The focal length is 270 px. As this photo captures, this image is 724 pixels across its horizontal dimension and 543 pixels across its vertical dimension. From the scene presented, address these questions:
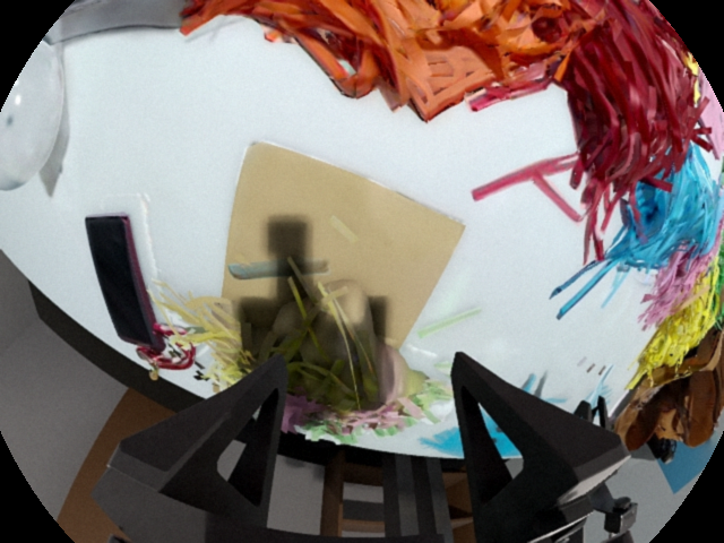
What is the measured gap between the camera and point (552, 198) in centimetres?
18.4

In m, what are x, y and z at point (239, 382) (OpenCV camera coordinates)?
(-0.039, 0.036, 0.077)

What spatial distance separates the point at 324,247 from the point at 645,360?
23.65 inches

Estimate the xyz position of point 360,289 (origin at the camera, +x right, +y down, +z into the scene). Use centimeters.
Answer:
(-0.1, 1.4, 21.4)

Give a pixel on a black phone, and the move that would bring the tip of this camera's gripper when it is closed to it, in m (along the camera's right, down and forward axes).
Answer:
[118,260], offset (-0.251, -0.050, 0.090)

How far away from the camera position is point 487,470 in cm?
7.2

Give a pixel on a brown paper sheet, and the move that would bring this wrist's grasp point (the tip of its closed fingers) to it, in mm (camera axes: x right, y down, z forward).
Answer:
[310, 190], offset (-39, -97, 75)

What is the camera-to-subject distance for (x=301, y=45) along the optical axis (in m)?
0.137

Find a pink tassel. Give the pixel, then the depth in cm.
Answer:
(296, 410), 19.6 cm

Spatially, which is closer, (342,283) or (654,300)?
(342,283)

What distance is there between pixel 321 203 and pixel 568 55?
227mm

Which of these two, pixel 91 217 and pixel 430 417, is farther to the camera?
pixel 430 417

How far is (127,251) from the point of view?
0.639ft

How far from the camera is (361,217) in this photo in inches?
7.62

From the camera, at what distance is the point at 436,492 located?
19.71 inches

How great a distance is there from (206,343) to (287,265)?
14.1 centimetres

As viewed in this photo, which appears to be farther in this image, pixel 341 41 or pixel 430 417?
pixel 430 417

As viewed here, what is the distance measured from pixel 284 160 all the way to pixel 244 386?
15.2 centimetres

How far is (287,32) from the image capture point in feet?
0.428

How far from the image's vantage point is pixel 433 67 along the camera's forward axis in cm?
14.1
